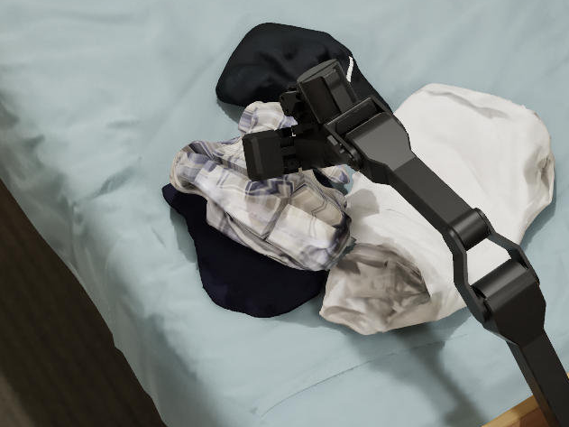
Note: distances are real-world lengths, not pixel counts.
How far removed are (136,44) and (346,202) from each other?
45.4 centimetres

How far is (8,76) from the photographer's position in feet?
9.69

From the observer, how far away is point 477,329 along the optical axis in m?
2.69

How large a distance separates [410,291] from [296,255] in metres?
0.17

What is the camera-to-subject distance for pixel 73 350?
361.1 cm

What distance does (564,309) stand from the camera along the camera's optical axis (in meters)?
2.70

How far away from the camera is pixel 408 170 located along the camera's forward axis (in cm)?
236.0

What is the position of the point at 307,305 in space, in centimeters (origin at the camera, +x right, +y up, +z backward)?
(3.1, -12.7, -273.0)

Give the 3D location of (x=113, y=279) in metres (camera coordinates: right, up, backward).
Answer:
(-0.244, -0.094, -2.830)

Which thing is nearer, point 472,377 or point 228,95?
point 472,377

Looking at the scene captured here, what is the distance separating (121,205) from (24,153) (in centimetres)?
24.5

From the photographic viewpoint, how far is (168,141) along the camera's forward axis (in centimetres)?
287.0

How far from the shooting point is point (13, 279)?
368.6cm

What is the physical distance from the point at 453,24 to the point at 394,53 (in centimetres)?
10.2

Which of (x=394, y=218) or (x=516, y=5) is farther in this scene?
(x=516, y=5)

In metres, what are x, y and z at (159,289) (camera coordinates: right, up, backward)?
(-0.175, -0.106, -2.768)

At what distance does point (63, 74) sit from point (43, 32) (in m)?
0.08

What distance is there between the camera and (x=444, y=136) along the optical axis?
9.041 ft

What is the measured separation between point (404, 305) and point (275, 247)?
0.629 ft

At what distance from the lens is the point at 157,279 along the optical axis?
2767 mm
